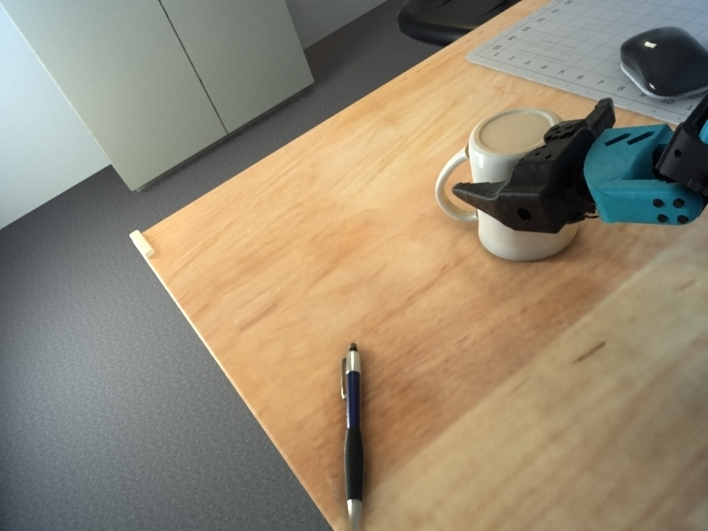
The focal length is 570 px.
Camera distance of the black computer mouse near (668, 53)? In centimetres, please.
around 53.7 cm
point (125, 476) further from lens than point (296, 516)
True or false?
true
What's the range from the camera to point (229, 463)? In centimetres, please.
around 127.7 cm
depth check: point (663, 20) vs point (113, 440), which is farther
point (113, 440)
